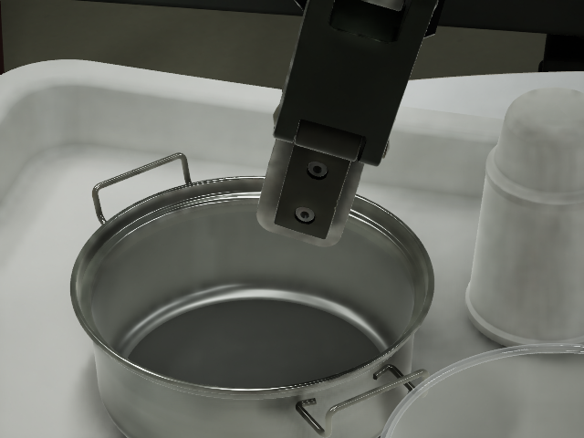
How far into the scene is the point at column 530, row 258, counting from the camera?
[A] 58.9 centimetres
[B] 20.7 centimetres
[C] 34.9 centimetres
[D] 12.3 centimetres

[A] 58.9 centimetres

Please report the distance between the lens and the point at column 281, row 147.
[A] 27.3 centimetres
[B] 49.1 centimetres

[B] 49.1 centimetres

What's the z-distance of the point at column 504, row 199 from the camera?
[A] 117.1 centimetres
[B] 29.3 centimetres
[C] 58.6 centimetres

[C] 58.6 centimetres

